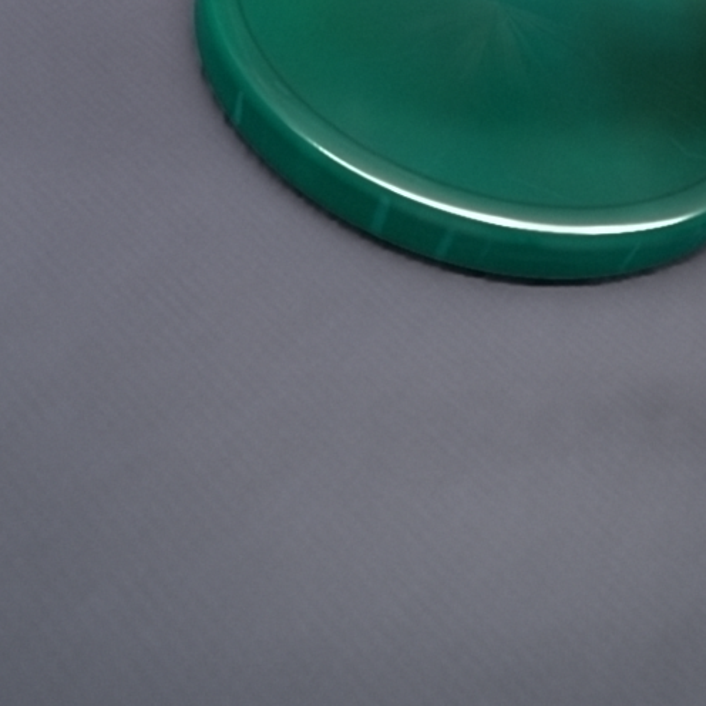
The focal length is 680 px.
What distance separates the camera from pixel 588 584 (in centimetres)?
7.0

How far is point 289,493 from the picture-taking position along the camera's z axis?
6.8 centimetres

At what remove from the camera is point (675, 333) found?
84mm

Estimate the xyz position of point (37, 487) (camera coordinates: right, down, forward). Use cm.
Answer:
(-3.0, 1.2, 6.4)

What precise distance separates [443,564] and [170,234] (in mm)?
46

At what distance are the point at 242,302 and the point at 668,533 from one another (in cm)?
4.9

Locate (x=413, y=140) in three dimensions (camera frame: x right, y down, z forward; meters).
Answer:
(0.007, -0.026, 0.080)

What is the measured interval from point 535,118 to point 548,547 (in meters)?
0.05

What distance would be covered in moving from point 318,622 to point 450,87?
64mm

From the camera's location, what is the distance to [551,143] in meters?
0.08

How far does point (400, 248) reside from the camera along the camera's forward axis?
82 millimetres

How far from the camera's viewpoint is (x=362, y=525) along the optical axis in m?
0.07

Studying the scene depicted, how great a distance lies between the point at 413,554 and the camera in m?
0.07

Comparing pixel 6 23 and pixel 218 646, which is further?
pixel 6 23

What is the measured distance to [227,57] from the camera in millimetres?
80

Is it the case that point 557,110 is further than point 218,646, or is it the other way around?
point 557,110

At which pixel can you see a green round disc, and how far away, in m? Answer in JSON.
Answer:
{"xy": [382, 46], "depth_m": 0.087}
